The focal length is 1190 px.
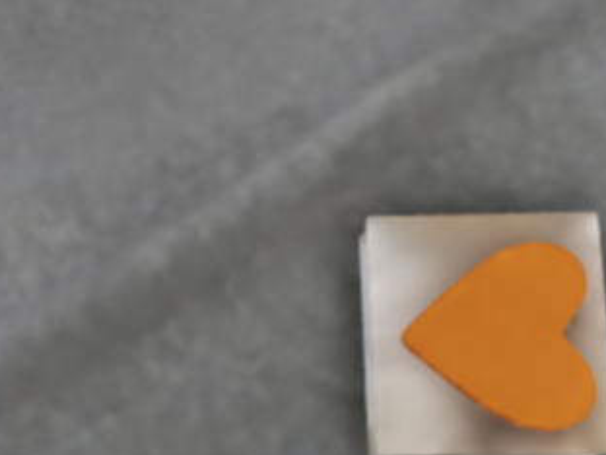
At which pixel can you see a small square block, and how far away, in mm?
(494, 382), 246 mm

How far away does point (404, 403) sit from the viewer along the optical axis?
248 mm

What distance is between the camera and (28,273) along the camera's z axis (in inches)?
10.67

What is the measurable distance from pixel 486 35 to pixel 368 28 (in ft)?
0.090

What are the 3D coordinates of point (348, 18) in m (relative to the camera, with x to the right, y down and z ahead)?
(0.011, -0.050, 0.288)

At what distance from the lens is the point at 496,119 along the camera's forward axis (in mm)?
285

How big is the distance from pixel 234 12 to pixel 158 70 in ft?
0.077

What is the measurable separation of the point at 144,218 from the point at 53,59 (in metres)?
0.048

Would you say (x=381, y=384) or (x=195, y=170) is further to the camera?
(x=195, y=170)

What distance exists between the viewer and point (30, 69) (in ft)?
0.934

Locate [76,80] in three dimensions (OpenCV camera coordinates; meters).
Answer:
(-0.054, -0.035, 0.284)

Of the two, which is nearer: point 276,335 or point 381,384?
point 381,384

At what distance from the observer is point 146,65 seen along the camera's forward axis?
0.285m

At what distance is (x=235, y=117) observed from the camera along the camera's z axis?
28.4 cm

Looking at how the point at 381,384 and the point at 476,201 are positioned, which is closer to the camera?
the point at 381,384

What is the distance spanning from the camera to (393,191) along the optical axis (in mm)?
279

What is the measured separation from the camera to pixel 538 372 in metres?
0.246

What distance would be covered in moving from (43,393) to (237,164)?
0.068 metres
